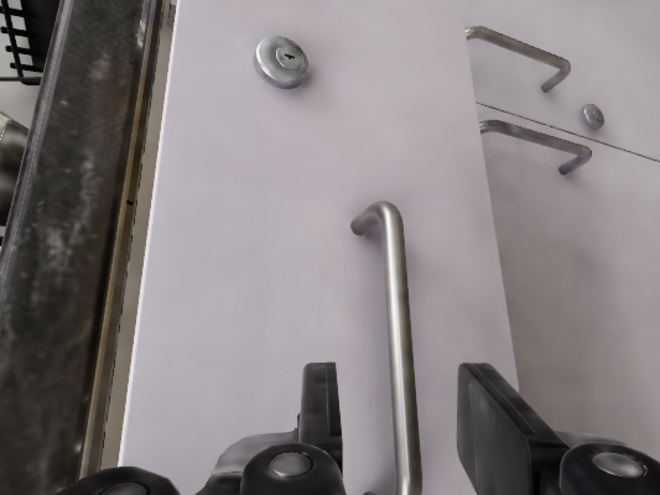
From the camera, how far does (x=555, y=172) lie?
0.37m

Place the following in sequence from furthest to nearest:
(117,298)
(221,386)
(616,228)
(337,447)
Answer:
(117,298) → (616,228) → (221,386) → (337,447)

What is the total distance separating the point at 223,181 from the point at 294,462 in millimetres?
135

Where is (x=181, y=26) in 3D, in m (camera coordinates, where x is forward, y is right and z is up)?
(0.191, -0.060, 0.090)

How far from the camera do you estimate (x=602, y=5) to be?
506mm

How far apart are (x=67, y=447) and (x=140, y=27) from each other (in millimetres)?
203

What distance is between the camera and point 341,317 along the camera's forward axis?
0.585 ft

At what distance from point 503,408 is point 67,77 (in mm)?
236

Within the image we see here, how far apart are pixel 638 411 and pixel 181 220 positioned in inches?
13.03

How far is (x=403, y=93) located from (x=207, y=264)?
0.13 metres

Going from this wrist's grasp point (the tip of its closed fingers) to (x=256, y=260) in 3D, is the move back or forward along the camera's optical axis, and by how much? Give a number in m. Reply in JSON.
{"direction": "forward", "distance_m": 0.068}

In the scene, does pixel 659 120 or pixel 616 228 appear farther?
pixel 659 120

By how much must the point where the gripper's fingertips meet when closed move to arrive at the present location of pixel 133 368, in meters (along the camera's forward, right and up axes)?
(0.040, -0.075, -0.003)

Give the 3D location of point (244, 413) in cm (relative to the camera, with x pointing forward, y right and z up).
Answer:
(15.3, -2.8, -5.4)

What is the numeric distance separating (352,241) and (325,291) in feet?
0.08

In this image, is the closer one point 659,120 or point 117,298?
point 659,120

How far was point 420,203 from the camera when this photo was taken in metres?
0.21

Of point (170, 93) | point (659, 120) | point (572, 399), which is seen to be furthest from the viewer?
point (659, 120)

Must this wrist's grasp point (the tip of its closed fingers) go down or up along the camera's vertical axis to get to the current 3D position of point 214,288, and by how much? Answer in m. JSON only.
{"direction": "up", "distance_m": 0.020}

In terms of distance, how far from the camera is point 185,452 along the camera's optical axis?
142 millimetres

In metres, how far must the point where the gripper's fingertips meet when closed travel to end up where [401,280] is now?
0.06

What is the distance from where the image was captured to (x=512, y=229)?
328 millimetres

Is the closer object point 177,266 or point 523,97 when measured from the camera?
point 177,266

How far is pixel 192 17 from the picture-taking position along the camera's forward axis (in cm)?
19.5

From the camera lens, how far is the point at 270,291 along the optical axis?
0.17m

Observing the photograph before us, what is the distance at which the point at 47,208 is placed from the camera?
20.0 centimetres

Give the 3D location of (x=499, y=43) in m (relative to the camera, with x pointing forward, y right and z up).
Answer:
(0.348, 0.125, 0.150)
